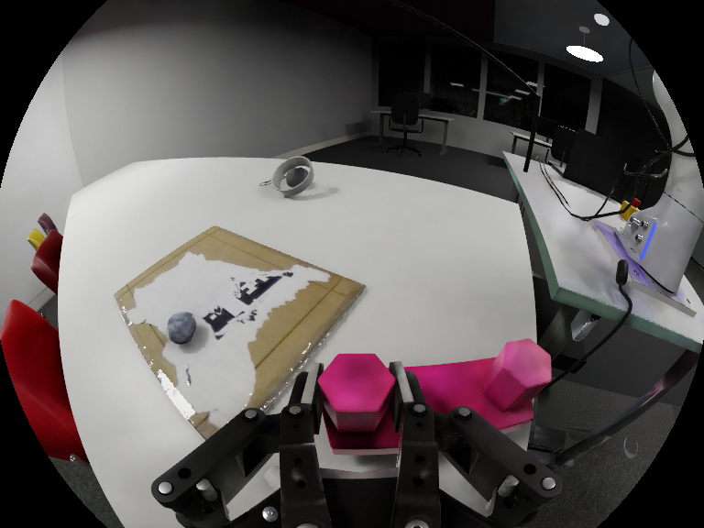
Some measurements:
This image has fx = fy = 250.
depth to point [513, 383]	0.107 m
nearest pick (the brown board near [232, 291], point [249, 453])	Point [249, 453]
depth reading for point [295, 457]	0.061 m
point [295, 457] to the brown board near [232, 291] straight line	0.224 m
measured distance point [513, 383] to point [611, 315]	0.272 m
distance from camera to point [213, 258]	0.300 m
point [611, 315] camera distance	0.195 m
